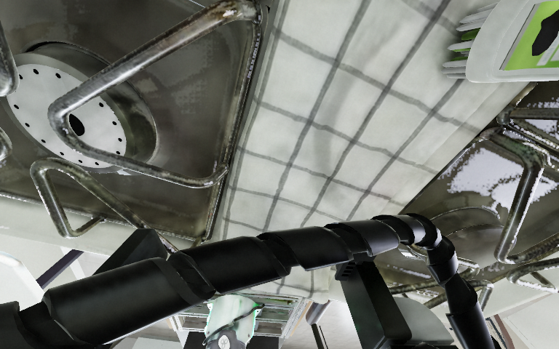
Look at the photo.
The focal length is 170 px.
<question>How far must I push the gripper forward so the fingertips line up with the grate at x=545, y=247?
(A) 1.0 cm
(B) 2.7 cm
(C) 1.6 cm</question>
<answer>B</answer>
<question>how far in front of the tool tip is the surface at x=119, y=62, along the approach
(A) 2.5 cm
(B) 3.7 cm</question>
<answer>A</answer>
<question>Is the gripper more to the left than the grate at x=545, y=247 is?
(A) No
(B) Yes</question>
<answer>B</answer>
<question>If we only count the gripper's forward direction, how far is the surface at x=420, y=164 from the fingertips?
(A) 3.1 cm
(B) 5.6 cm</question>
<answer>B</answer>
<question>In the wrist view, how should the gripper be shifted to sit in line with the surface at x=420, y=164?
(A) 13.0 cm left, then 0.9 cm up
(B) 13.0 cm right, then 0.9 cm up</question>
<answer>B</answer>
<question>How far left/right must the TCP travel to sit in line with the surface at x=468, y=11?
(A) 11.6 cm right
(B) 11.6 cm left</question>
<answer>A</answer>
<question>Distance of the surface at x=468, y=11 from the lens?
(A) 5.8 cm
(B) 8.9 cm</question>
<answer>B</answer>
